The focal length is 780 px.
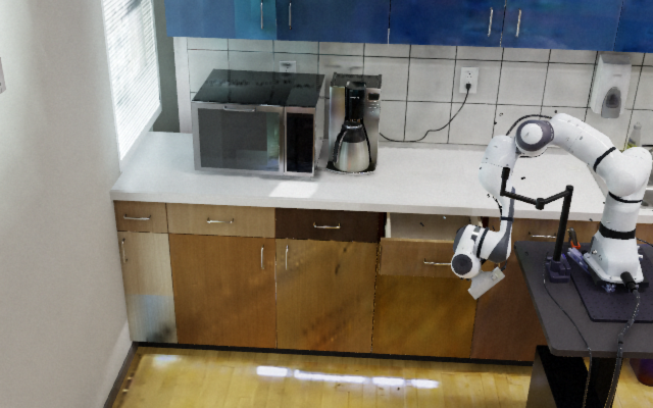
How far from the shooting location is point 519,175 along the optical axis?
10.932 ft

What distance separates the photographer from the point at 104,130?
303.1 centimetres

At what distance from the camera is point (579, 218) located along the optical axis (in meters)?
3.064

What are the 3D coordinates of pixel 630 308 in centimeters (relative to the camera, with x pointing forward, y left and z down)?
(248.9, -96.8, 33.4)

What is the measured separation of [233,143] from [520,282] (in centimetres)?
132.4

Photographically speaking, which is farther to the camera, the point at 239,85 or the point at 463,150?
the point at 463,150

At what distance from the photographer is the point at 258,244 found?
323.6 centimetres

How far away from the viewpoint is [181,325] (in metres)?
3.454

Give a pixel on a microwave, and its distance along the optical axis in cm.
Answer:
[256,138], 317.2 cm

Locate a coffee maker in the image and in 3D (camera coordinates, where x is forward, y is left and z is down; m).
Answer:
(364, 99), at (3.237, -0.159, -0.434)

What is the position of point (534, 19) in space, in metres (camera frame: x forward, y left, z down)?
(2.969, -0.790, -0.701)

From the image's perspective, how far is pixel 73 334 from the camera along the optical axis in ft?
9.197

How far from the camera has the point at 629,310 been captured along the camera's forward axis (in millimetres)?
2479

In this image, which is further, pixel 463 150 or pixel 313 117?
pixel 463 150

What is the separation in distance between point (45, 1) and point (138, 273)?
1.304 meters

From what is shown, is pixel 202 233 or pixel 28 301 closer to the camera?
pixel 28 301

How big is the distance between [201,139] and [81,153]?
553 millimetres

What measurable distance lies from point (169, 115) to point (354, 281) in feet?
4.371

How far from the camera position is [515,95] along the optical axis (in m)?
3.495

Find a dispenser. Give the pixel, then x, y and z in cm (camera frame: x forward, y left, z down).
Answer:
[611,103], at (337.5, -123.4, -43.5)

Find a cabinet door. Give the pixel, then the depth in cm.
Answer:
[214, 309], 340.3 cm
